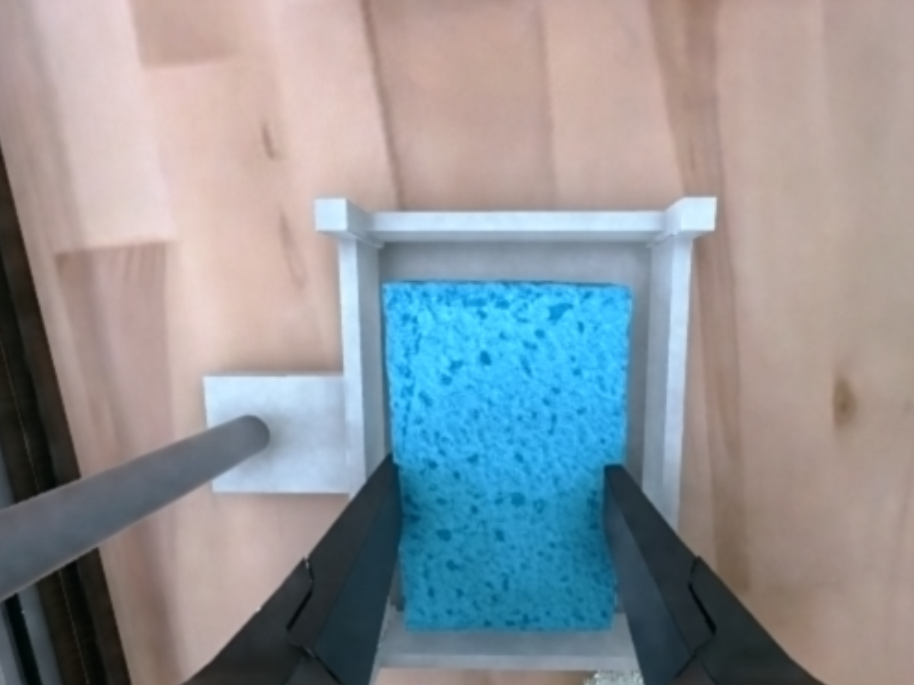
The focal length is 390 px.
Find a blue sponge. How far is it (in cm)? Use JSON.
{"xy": [464, 438], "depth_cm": 10.5}
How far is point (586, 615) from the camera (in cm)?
11.6
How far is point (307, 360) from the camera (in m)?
0.138
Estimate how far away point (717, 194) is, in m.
0.130
